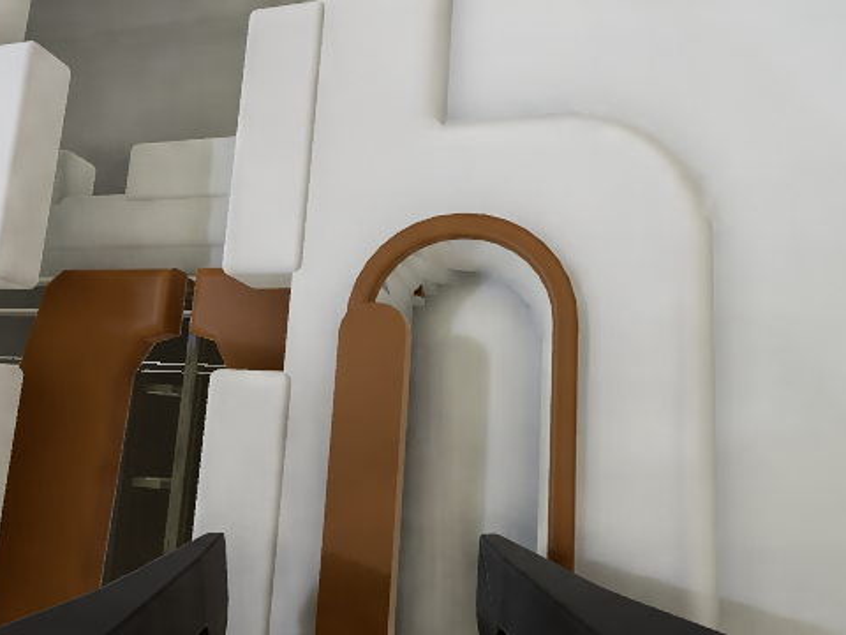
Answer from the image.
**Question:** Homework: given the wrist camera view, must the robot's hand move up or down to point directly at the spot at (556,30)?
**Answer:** Up.

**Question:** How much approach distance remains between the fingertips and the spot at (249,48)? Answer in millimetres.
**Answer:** 58 mm.

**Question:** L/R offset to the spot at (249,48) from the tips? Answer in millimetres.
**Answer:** 20 mm left.

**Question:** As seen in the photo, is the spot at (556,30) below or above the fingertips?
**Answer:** Above.

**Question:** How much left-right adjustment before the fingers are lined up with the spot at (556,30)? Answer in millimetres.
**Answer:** 37 mm right.

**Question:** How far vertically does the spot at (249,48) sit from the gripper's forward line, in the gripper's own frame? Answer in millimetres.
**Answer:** 80 mm up.

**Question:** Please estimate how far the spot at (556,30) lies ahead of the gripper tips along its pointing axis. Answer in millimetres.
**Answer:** 43 mm.

